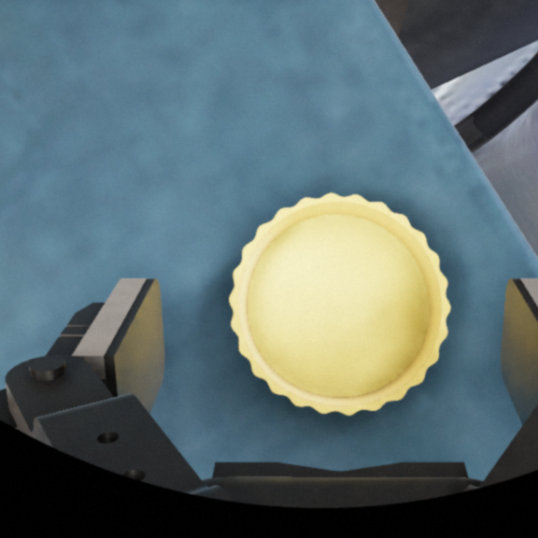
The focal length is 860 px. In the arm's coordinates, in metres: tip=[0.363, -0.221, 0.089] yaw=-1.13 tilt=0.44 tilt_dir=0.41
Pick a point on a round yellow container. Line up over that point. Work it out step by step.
Round yellow container: at (313, 335)
Spot straight below the gripper: (330, 324)
Error right in the image ≈ -0.004 m
Error up in the image ≈ -0.002 m
Image right, in the arm's axes = (cos(yaw), sin(yaw)) = (cos(-1.13), sin(-1.13)) = (0.427, -0.904)
Image up, in the arm's axes = (-sin(yaw), cos(yaw)) = (0.904, 0.427)
Move = error right × image right + error up × image up = -0.004 × (0.427, -0.904) + (-0.002) × (0.904, 0.427) = (-0.004, 0.003) m
Target = tip + move = (0.363, -0.221) + (-0.004, 0.003) = (0.359, -0.218) m
Distance to move = √((-0.004)² + 0.003²) = 0.005 m
Lined up before moving (within 0.02 m)? 0.005 < 0.02, so yes
